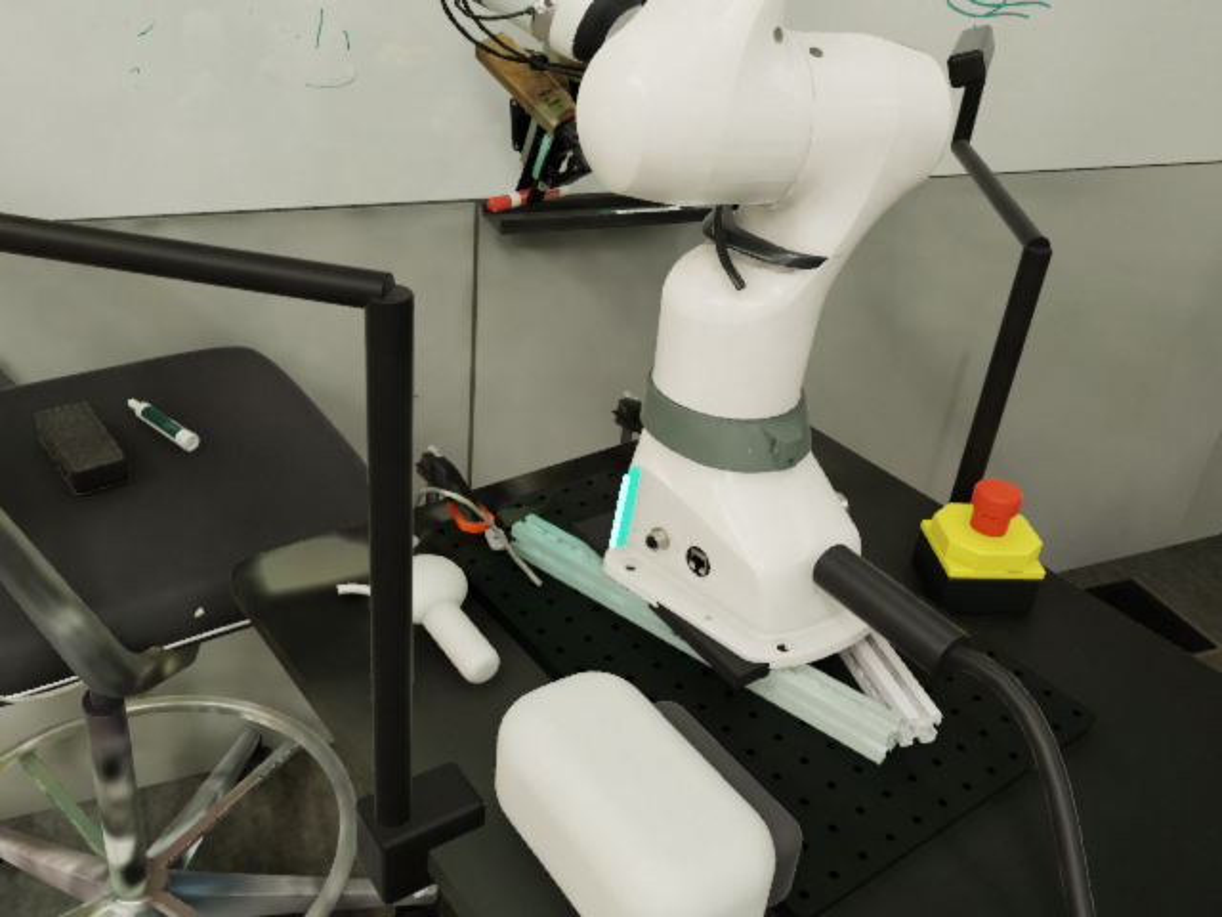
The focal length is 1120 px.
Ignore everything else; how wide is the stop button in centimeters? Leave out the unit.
9.9
